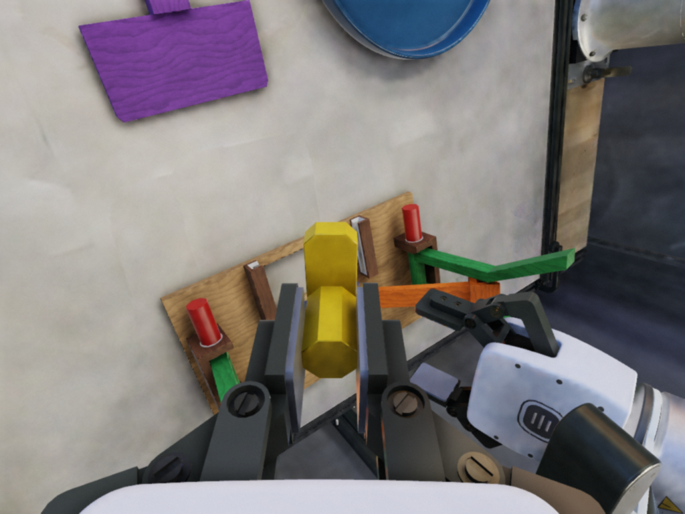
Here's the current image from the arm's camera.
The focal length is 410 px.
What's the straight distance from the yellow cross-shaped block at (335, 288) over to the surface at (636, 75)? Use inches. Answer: 42.7 in
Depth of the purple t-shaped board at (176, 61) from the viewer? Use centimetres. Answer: 32.1 cm
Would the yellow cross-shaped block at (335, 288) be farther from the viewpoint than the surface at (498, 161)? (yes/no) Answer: no
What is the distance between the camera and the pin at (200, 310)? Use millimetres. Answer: 358 mm
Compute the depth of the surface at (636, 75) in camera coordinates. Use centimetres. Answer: 91.0 cm
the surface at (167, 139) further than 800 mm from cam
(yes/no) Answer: no
